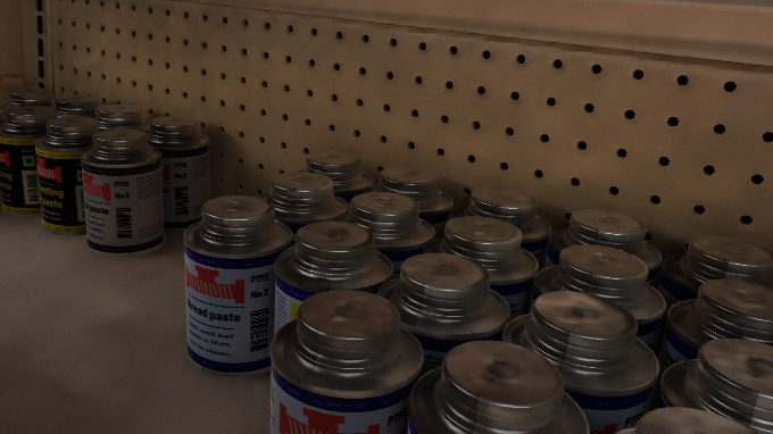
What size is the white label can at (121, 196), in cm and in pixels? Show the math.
Physical span ~ 10.9 cm
Opposite edges: (120, 128), (123, 256)
Span in the image = sqrt((123 - 120)**2 + (256 - 128)**2) = 128 px
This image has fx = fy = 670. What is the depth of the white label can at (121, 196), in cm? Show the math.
Distance = focal length * physical span / span in the image = 670 * 10.9 / 128 = 57.1 cm
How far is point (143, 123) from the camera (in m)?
0.698
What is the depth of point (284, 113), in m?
0.591
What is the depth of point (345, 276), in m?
0.351
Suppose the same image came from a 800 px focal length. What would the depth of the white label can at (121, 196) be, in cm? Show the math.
Distance = focal length * physical span / span in the image = 800 * 10.9 / 128 = 68.1 cm
